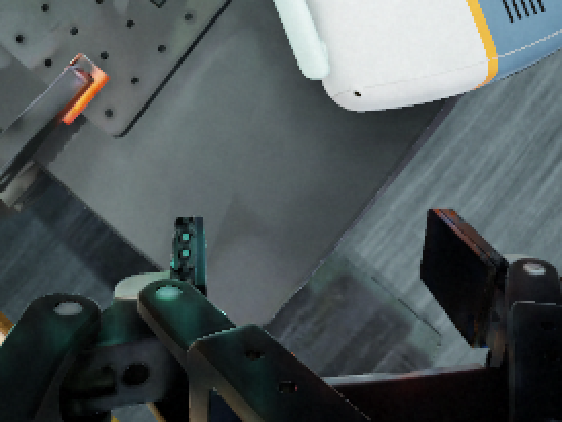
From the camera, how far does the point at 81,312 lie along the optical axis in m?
0.107

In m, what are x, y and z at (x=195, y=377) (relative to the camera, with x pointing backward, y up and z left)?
(-0.097, -0.027, 0.013)

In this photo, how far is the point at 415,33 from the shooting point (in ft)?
0.955

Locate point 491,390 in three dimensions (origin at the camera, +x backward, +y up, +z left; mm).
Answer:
(-94, -29, -34)

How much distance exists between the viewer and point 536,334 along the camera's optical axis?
96 mm

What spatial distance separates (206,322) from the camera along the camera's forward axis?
106mm

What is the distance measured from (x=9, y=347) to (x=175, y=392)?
36 millimetres

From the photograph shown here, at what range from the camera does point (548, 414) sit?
0.257 feet

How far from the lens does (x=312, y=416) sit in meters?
0.079

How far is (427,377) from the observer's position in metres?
0.098

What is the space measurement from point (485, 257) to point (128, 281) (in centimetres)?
7.9

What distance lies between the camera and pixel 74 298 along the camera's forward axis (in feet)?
0.363

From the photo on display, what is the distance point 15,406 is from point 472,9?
0.278 meters

